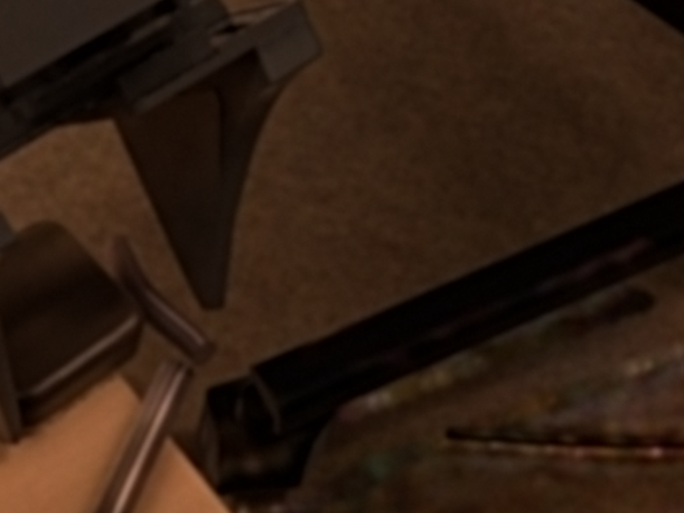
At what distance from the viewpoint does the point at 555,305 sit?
116.9 cm

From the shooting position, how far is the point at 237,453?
1136mm

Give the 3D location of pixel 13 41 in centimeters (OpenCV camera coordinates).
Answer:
(-7.4, -4.8, 50.3)

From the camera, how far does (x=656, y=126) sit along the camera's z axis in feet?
4.50

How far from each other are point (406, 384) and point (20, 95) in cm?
68.2

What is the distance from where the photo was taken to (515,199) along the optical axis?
132.1 centimetres

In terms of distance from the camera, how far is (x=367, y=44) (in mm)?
1371

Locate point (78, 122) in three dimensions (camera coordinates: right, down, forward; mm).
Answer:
(-70, -36, 600)

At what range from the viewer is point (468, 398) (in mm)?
1234

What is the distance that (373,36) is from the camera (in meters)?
1.38

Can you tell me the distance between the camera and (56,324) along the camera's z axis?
25.99 inches

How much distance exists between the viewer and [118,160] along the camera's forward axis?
50.74 inches

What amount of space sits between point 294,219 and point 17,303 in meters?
0.63

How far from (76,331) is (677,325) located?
685 mm

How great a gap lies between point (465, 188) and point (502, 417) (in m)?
0.16

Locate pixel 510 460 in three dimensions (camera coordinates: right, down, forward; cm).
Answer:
(9.3, 11.3, 121.6)

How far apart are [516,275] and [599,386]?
127 mm
